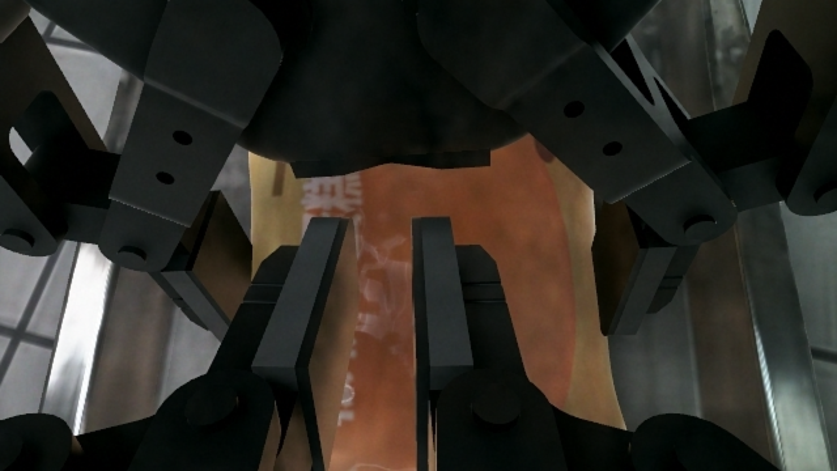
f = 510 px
Am I to the right of the spot at (757,54), meaning I should slide left? Yes or no? Answer: no
Is the spot at (109,327) inside 4 cm of the manipulator's finger tips? Yes or no? Answer: no
Which direction and how far sideways to align the fingertips with the spot at (249,271) in centimetres? Just the number. Positive means right. Answer: -3.6
Would moving the gripper 2 cm in its pointing direction leave it still before the spot at (249,271)? Yes or no? Answer: yes
What's the z-distance of the spot at (757,54) from the camera in centimetres? Just the number. Answer: 8.4
